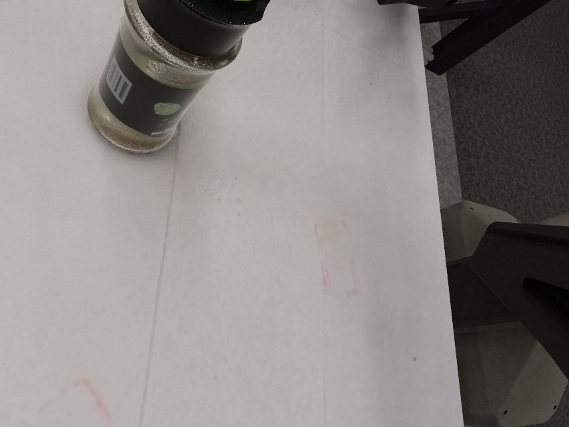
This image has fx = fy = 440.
Checking the spice jar at <161, 57> against the point at <128, 85>, the one with less depth is the spice jar at <161, 57>.
Checking the point at <497, 277> against the point at <465, 209>, the one with less depth is the point at <497, 277>.
Checking the point at <472, 417> against the point at <568, 229>, the one with less depth is the point at <568, 229>.
Checking the point at <550, 299> against the point at <486, 147>, the one with less depth is the point at <550, 299>.
A straight line from the point at <568, 229> to the point at <497, 277> would be 0.9 in long.
A string stretched from the point at <550, 299> to the point at <128, 85> would measure 6.3 in.
